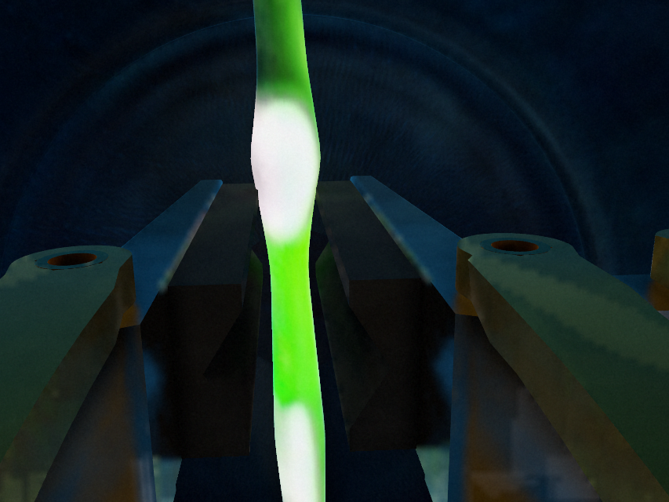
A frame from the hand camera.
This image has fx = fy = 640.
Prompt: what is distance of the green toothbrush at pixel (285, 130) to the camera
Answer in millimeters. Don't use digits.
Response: One hundred fourteen millimetres.

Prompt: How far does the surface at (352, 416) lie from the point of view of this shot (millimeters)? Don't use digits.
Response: Seventy-two millimetres.

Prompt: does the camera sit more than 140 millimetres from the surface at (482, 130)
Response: Yes.

